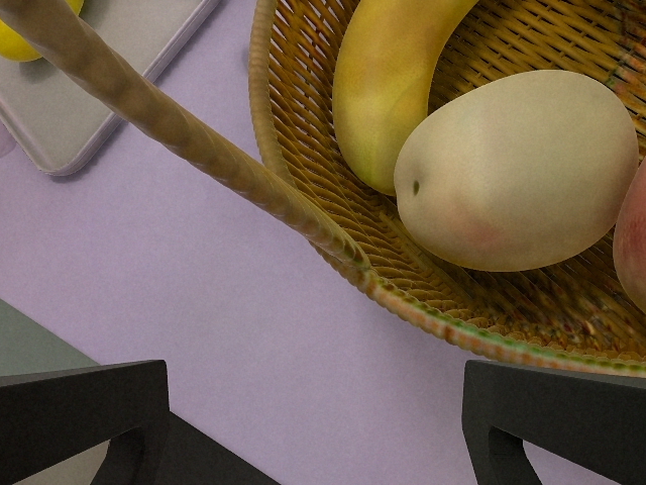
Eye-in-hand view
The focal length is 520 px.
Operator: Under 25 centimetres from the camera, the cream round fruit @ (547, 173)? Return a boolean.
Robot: true
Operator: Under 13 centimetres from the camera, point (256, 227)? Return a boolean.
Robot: false
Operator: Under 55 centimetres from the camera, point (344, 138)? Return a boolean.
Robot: true
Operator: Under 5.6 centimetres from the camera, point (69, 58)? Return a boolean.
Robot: false
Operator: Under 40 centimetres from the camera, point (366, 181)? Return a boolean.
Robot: true
